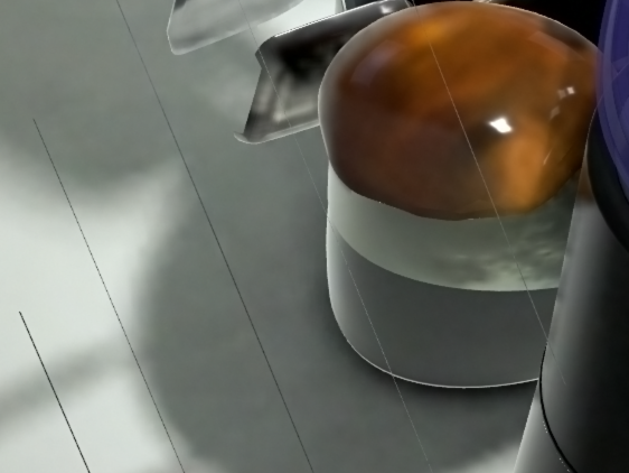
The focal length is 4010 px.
### In this picture, how far from the camera is the point at [490, 53]?
844 mm.

### In this picture, how far from the camera is the point at [396, 142]?
833 mm.

### In this picture, how far from the camera is the point at [229, 80]?
1134 mm.

### In this picture, how far from the camera is the point at [379, 450]?
1064 mm.

